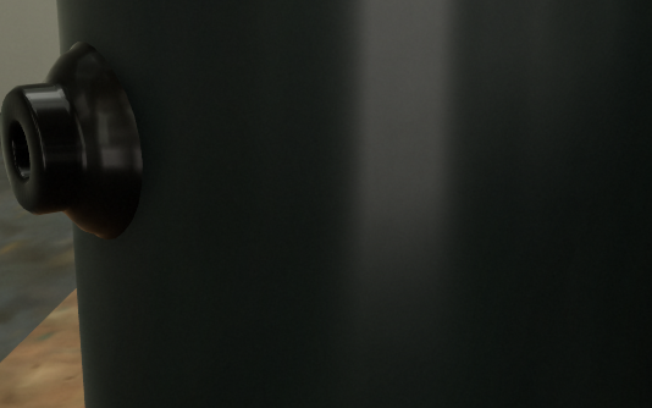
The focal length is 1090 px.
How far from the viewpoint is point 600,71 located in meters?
0.08

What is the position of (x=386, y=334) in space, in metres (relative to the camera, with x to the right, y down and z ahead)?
(0.005, 0.011, 0.090)

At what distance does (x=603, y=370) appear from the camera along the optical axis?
0.09 m

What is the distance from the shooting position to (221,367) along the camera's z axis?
0.319 feet

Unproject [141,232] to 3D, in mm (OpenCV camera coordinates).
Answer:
(-17, 3, 100)

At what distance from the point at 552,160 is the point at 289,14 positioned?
0.02m

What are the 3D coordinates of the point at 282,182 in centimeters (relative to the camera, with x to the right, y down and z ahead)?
(-0.4, -0.2, 8.9)

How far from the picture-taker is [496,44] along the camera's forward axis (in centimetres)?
8.2

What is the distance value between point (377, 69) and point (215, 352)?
0.03m

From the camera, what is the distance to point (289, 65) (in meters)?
0.09

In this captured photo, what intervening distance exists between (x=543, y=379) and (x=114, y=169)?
4.1 cm

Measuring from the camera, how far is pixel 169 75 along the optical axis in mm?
92

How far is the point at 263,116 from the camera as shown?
8.8 centimetres

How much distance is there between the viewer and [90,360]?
116 millimetres

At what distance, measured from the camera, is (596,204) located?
3.40 inches

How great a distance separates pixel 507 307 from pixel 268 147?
0.02 m
